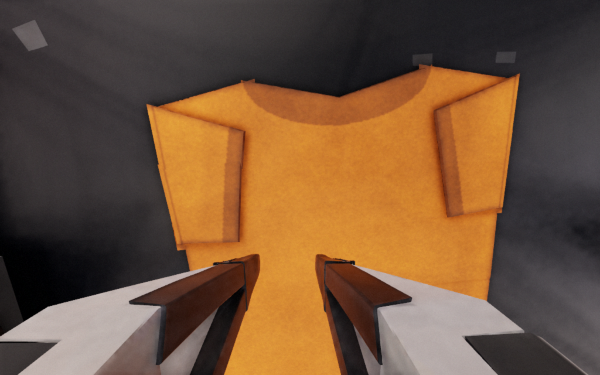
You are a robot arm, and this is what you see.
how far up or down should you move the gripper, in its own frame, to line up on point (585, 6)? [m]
0.195 up

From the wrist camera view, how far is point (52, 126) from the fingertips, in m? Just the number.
0.237

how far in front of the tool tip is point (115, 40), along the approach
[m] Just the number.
0.073

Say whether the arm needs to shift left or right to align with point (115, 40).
left

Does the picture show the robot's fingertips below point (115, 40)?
yes

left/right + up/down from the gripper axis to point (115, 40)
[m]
0.146 left, 0.156 up

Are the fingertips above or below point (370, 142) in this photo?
below

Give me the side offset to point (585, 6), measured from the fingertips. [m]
0.267 right

